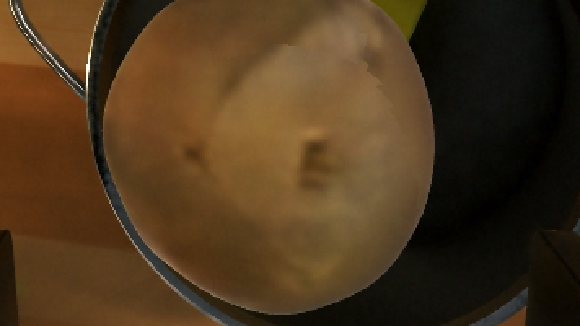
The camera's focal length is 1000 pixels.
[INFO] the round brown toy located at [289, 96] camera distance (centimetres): 21
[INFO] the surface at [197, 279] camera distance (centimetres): 24
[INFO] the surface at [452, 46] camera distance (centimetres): 29
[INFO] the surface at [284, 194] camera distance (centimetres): 22
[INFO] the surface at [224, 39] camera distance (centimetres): 21
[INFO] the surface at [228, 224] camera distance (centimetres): 22
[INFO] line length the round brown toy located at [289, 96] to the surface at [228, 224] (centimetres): 3
